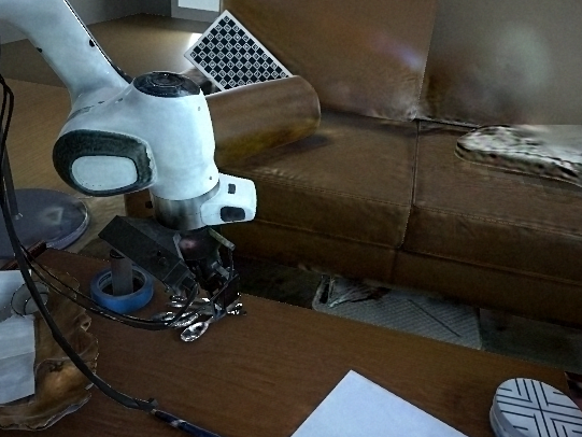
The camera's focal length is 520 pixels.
Q: How much distance separates the camera from the spot at (325,65)?
A: 1.65 m.
Q: Compute the depth of the spot at (442,323) in camera coordinates.
A: 1.44 m.
Q: Can you tell me whether the brown cylinder near (252,124) or the dark pen near (190,428) is closer to the camera?
A: The dark pen.
Q: What's the range from the camera to the spot at (364,314)?
A: 1.44 m.
Q: How far away does the spot at (318,172) sit from the point where this was shot?
A: 1.33 m.
